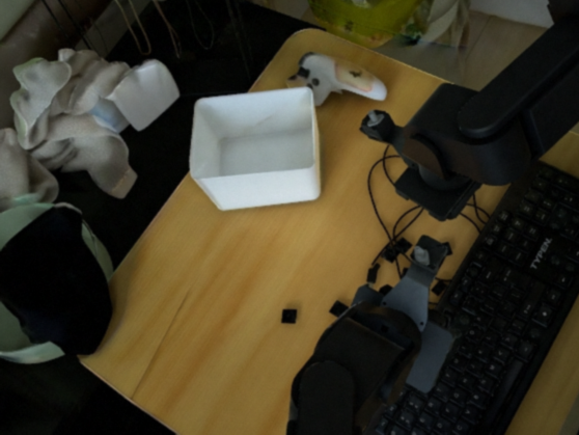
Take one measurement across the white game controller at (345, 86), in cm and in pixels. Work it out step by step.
Actual size ≈ 13.2 cm
Edges: (294, 73), (385, 96)
Size in pixels = √((385 - 294)² + (96 - 73)²) = 94 px
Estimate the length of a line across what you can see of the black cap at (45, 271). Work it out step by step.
Actual size ≈ 18.3 cm
Edges: (28, 224), (77, 354)
Size in pixels = √((77 - 28)² + (354 - 224)²) = 139 px
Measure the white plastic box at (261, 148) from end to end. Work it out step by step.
Actual size ≈ 16.2 cm
Edges: (189, 156), (318, 142)
Size in pixels = √((318 - 189)² + (156 - 142)²) = 130 px
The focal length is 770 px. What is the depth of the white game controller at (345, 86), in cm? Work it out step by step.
Distance from the camera = focal length × actual size / size in pixels = 770 × 13.2 / 94 = 108.1 cm
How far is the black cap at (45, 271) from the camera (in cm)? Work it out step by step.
Distance from the camera = focal length × actual size / size in pixels = 770 × 18.3 / 139 = 101.4 cm
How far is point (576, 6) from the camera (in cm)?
69.2
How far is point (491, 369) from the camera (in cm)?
86.1
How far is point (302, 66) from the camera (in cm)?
106.5
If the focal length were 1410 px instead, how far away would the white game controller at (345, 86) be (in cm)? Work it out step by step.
Distance from the camera = focal length × actual size / size in pixels = 1410 × 13.2 / 94 = 198.0 cm
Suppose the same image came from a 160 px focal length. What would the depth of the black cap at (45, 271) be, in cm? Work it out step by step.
Distance from the camera = focal length × actual size / size in pixels = 160 × 18.3 / 139 = 21.1 cm
